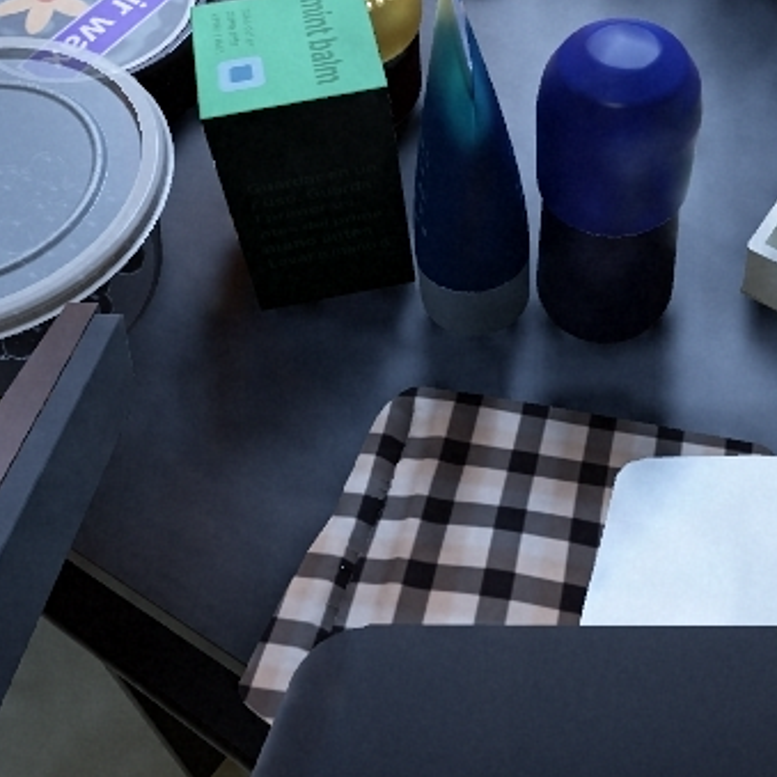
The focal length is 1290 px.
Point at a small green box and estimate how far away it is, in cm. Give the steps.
Location: (283, 168)
Endpoints: (213, 160), (394, 130)
Apparent size = √((394 − 213)² + (160 − 130)²) = 183 px
Physical size ≈ 4.9 cm
Distance from the camera = focal length × physical size ÷ apparent size = 1290 × 4.9 ÷ 183 = 34.5 cm
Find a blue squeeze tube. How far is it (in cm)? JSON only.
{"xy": [454, 173], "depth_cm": 32.6}
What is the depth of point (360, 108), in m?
0.34
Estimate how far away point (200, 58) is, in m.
0.35
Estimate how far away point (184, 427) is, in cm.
37.4
